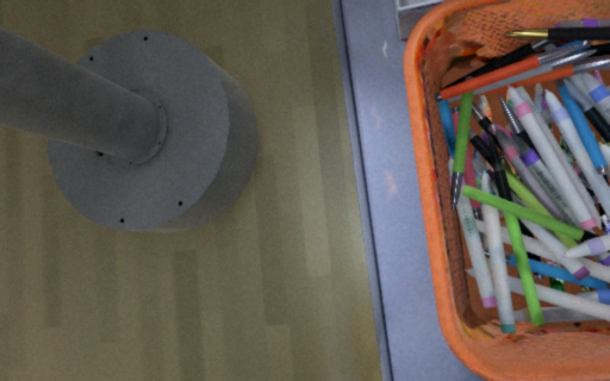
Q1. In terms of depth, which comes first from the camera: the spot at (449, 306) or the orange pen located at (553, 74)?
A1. The spot at (449, 306)

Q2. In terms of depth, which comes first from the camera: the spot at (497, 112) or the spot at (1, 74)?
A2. The spot at (497, 112)

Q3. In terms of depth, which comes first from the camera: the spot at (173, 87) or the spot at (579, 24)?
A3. The spot at (579, 24)

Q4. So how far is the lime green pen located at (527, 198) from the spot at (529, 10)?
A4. ~13.6 cm

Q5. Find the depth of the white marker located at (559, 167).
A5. ~37.8 cm

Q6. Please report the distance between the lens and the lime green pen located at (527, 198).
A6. ~39.2 cm

